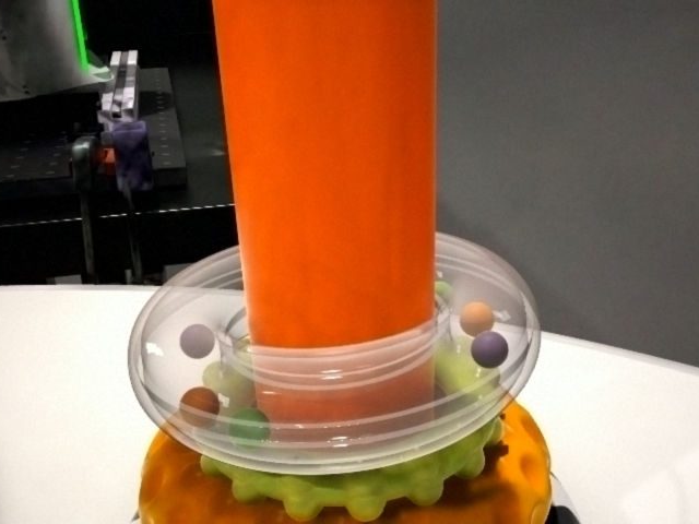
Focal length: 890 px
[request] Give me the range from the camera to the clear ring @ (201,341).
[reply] I'd estimate 16.0cm.
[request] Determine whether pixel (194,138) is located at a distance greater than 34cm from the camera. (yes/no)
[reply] yes
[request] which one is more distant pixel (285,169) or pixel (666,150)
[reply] I'd go with pixel (666,150).
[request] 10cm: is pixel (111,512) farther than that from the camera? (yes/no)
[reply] yes
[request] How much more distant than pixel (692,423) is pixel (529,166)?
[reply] My estimate is 135.0cm.
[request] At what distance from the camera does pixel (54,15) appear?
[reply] The depth is 66.9cm.
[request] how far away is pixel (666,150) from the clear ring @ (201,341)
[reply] That's roughly 143.0cm.
